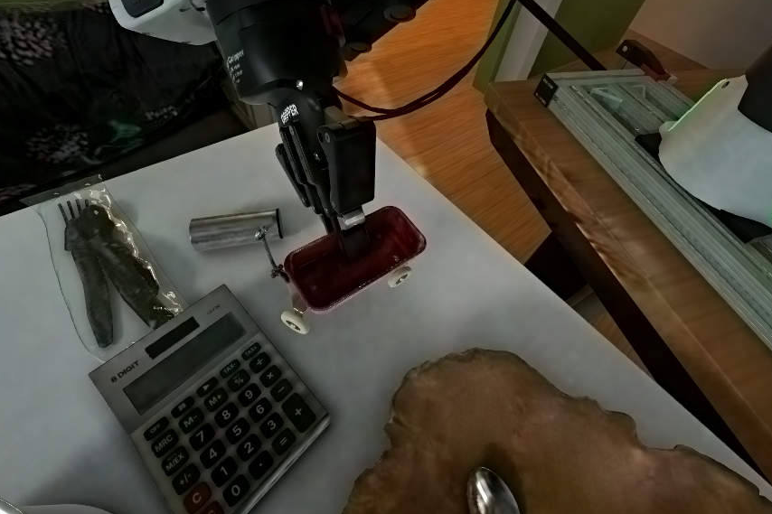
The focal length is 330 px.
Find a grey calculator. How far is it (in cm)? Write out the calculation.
Location: (221, 376)
Edges: (157, 327), (266, 491)
Size in pixels = sqrt((266 - 157)^2 + (491 - 327)^2) = 197 px
True size: about 14.2 cm
Depth = focal length * true size / size in pixels = 330 * 14.2 / 197 = 23.8 cm
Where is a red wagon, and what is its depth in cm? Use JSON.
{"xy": [394, 238], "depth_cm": 26.8}
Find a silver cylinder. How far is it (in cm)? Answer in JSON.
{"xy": [230, 235], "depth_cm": 32.0}
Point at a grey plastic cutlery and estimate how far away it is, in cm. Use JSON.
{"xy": [81, 221], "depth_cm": 31.9}
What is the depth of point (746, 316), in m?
0.332
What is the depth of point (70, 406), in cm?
24.4
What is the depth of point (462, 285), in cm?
34.4
